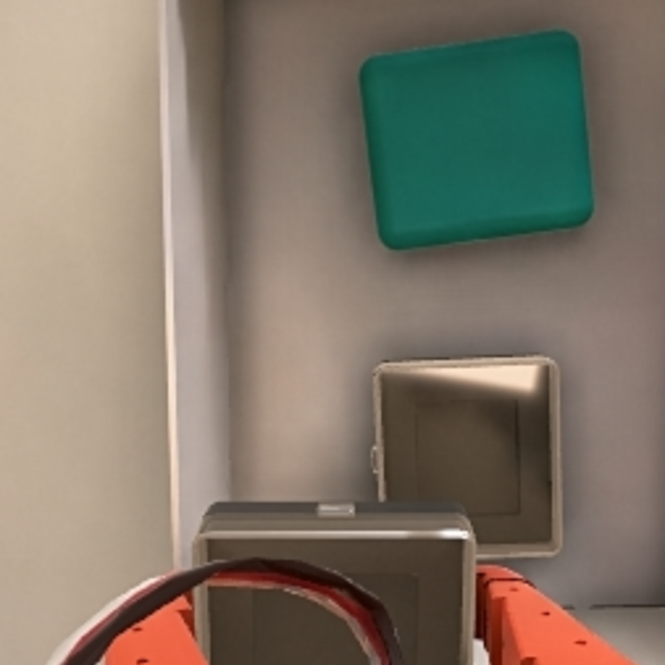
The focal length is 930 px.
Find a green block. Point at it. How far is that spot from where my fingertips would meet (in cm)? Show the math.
Where the fingertips would meet: at (391, 583), depth ≈ 16.5 cm
Green block: at (498, 151), depth ≈ 19.9 cm
Ahead = object depth − fingertip depth = 19.9 − 16.5 = 3.4 cm
Right of the fingertips ≈ 2.3 cm
Down from the fingertips ≈ -8.7 cm
Straight-line distance = √(ahead² + right² + down²) = √(3.4² + 2.3² + (-8.7)²) = 9.6 cm
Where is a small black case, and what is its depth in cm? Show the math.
Position in the image: (450, 445)
Opposite edges: (373, 459), (559, 454)
Apparent size = √((559 − 373)² + (459 − 454)²) = 186 px
Actual size ≈ 4.2 cm
Depth = focal length × actual size / apparent size = 930 × 4.2 / 186 = 21.0 cm
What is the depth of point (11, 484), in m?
0.233
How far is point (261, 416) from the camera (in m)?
0.225
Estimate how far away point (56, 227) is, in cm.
22.3
